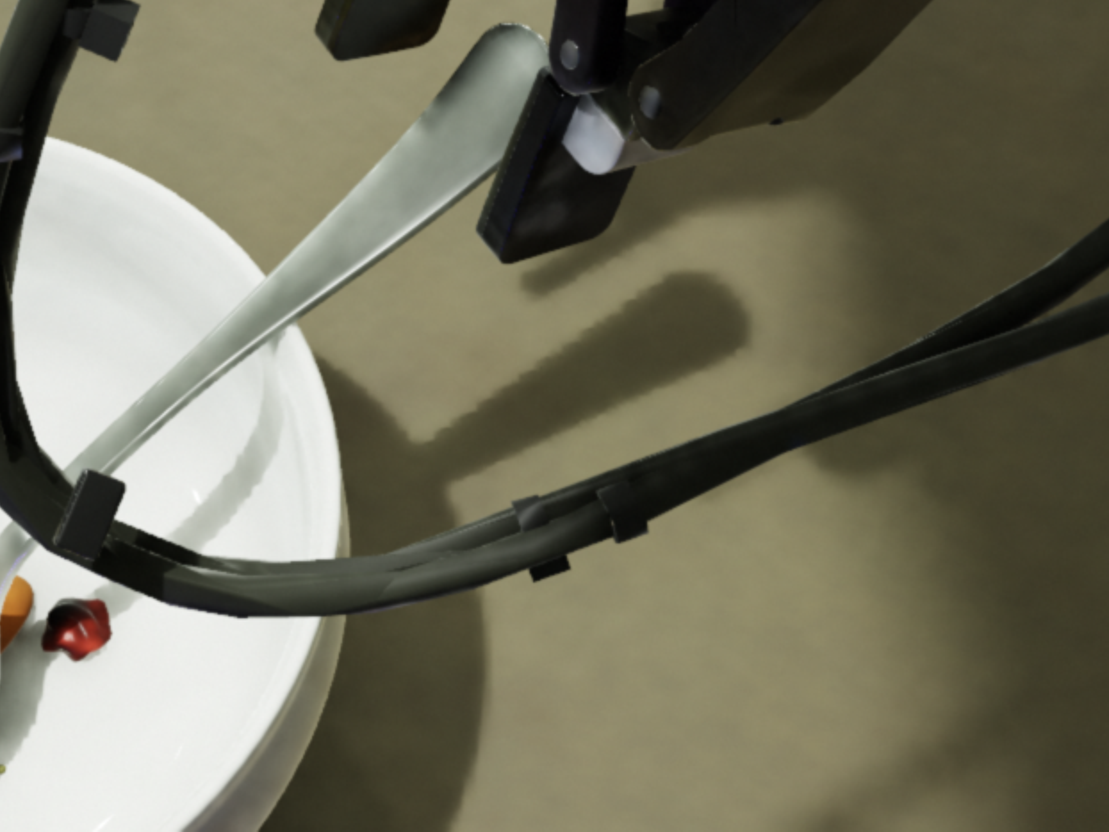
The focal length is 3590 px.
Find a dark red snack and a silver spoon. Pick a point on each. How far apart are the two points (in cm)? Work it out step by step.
Dark red snack: at (68, 624), depth: about 63.2 cm
Silver spoon: at (364, 218), depth: about 60.0 cm
Gap across the image: about 8.9 cm
Depth gap = 63.2 - 60.0 = 3.2 cm
Total distance = sqrt(gap across the image^2 + depth gap^2) = sqrt(8.9^2 + 3.2^2) = 9.5 cm
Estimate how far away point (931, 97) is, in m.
0.708
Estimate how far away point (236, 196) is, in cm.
70.2
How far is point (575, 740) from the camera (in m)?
0.635
